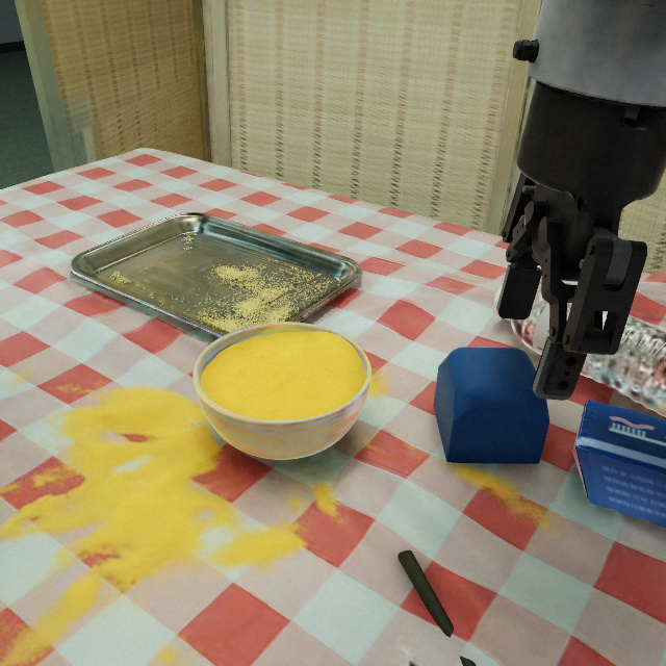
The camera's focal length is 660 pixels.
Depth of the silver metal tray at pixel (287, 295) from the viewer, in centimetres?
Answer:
about 61.9 cm
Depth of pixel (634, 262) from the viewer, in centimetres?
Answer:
about 31.2 cm
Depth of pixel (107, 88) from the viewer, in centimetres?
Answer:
about 118.5 cm
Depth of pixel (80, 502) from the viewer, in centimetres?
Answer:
about 39.5 cm
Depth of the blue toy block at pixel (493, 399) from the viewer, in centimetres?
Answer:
about 40.9 cm
